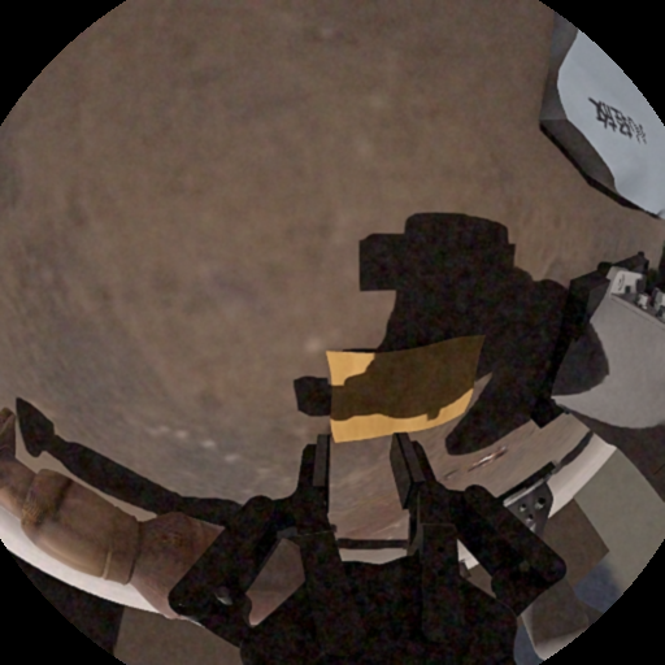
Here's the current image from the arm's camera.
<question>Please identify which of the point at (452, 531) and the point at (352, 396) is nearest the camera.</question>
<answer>the point at (452, 531)</answer>
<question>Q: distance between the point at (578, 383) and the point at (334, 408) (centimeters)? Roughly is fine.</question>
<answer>22 centimeters</answer>
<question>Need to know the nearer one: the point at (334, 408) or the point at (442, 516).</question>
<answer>the point at (442, 516)</answer>
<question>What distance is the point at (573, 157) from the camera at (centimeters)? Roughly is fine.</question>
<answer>11 centimeters</answer>
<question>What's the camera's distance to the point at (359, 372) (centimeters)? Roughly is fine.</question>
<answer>15 centimeters</answer>
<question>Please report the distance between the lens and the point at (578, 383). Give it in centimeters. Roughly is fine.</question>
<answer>16 centimeters</answer>
